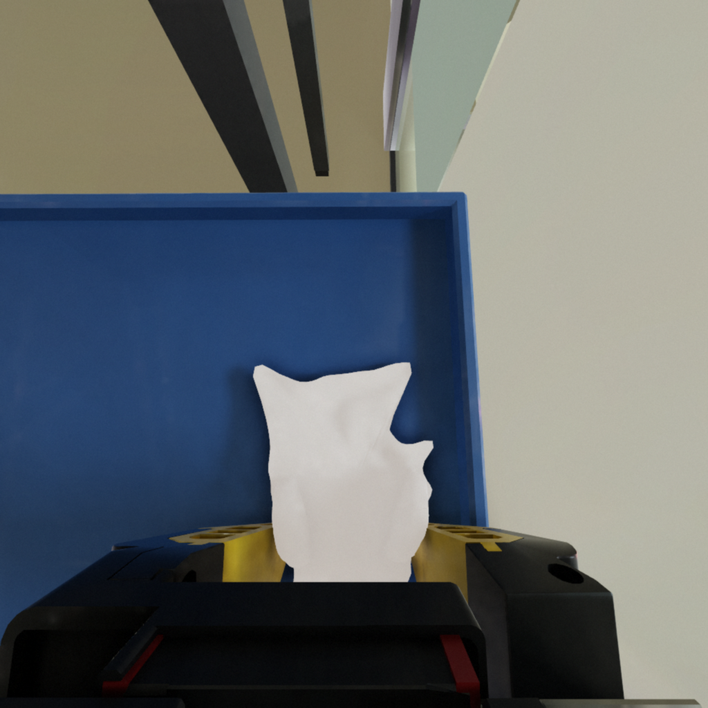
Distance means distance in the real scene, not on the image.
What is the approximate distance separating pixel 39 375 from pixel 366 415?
164 mm

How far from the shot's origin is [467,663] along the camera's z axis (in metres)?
0.033

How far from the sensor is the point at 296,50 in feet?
1.581

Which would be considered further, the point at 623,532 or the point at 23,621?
the point at 623,532

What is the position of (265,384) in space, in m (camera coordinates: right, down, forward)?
(-0.041, 0.014, 0.121)

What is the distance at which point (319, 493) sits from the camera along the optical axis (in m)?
0.112

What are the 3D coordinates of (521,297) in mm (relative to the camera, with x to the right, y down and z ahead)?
(311, -104, 486)

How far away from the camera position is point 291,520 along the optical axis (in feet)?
0.319

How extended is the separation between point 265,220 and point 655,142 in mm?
407

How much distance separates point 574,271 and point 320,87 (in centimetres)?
62.6

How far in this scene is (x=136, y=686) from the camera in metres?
0.031

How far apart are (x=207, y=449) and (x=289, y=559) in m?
0.063

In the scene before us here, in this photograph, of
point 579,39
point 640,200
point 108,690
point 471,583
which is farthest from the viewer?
point 579,39

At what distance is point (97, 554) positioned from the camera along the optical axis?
0.394 feet

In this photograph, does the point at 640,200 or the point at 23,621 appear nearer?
the point at 23,621

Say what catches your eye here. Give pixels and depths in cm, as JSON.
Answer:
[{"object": "white cloth", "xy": [330, 442], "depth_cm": 11.6}]

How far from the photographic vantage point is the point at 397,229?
5.55 inches

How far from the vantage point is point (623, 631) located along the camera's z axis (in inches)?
11.92
